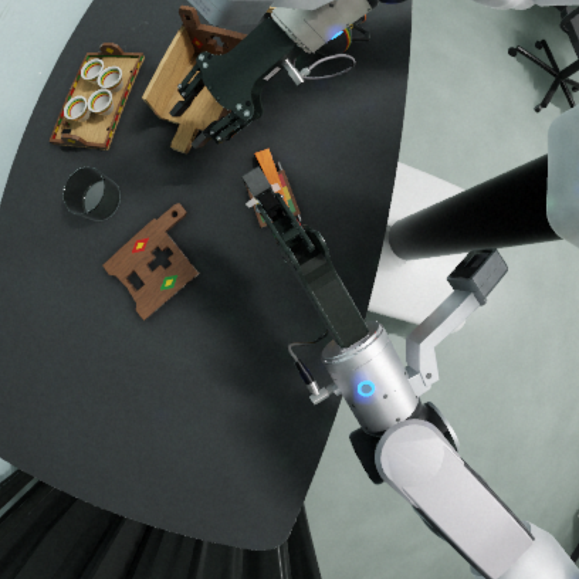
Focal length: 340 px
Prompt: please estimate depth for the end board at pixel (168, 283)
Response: 16.4 inches.

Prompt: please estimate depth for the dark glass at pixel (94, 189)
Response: 16.0 inches.

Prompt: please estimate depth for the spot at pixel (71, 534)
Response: 18.8 inches.

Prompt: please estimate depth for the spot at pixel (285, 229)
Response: 9.2 inches.

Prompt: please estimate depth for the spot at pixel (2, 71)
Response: 11.6 inches.

